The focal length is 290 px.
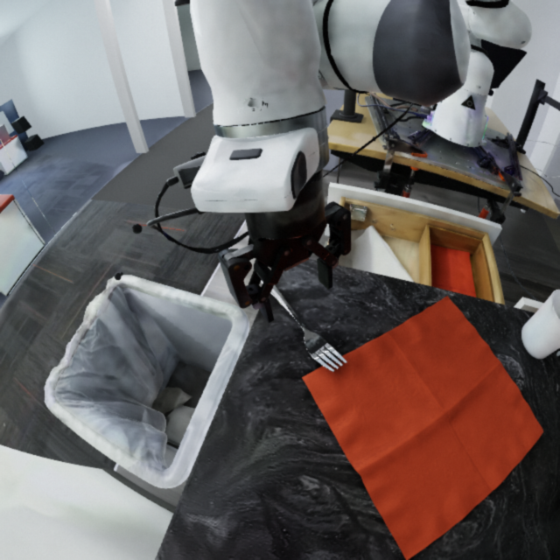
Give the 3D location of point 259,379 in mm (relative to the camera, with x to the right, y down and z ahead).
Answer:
(-24, 115, 315)

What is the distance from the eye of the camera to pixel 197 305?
0.58 metres

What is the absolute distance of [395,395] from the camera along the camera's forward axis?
0.947 feet

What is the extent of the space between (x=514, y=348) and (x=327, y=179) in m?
1.97

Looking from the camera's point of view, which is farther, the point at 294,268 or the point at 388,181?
the point at 388,181

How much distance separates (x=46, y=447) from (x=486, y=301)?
1.78 metres

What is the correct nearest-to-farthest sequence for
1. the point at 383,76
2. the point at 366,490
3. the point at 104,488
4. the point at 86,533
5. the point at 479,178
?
the point at 383,76, the point at 366,490, the point at 86,533, the point at 479,178, the point at 104,488

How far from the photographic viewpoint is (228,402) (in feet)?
0.98

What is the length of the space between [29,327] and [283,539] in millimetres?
2014

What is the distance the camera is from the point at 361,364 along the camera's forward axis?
0.32 meters

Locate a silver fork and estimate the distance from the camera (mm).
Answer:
(312, 344), 337 mm

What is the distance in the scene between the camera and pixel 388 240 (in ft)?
2.16

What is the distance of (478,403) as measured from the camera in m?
0.27

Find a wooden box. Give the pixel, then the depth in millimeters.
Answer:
(482, 268), 532 millimeters

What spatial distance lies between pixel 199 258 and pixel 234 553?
154.6cm

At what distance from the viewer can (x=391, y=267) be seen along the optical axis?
1.927ft

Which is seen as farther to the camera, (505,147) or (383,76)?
(505,147)

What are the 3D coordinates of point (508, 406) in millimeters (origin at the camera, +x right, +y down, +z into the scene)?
(293, 162, 257)

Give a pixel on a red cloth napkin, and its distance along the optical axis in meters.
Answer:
(435, 408), 0.270 meters

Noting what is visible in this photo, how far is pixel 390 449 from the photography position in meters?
0.25
